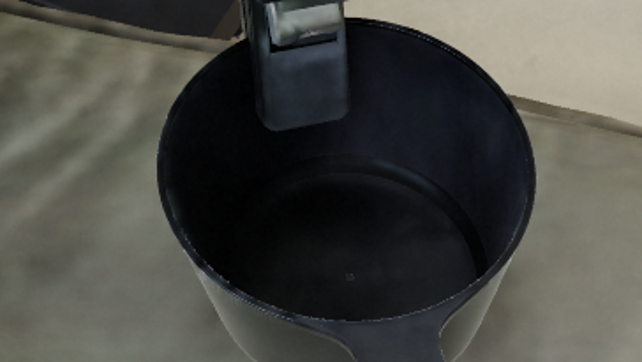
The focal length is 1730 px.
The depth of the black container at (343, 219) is 41.6 cm.
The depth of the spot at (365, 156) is 42.6 cm.
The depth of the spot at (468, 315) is 35.8 cm.
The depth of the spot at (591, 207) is 45.9 cm.
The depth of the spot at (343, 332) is 34.1 cm.
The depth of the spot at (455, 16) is 115.1 cm.
